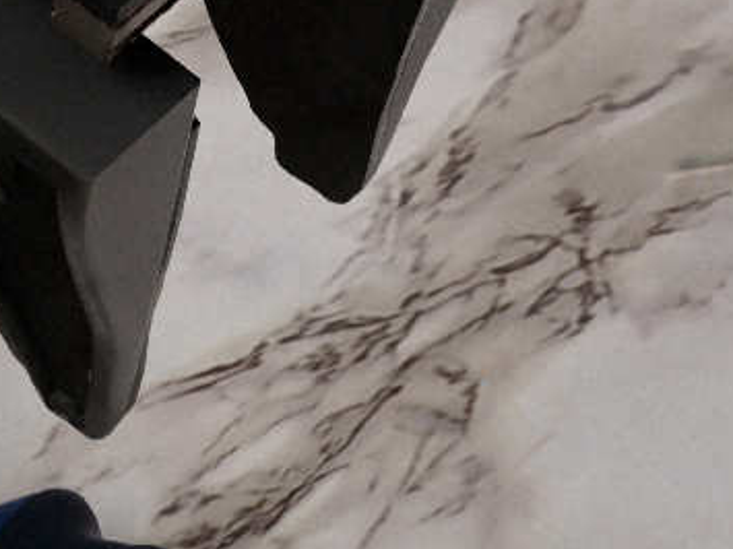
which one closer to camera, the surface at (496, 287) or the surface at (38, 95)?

The surface at (38, 95).

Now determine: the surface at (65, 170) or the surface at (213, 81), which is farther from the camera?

The surface at (213, 81).

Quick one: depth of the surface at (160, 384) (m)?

Approx. 0.738 meters.

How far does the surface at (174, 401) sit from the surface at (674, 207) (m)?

Approx. 0.086 meters.

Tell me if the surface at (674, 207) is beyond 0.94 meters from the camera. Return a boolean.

False

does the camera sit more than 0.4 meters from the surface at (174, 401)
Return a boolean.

True

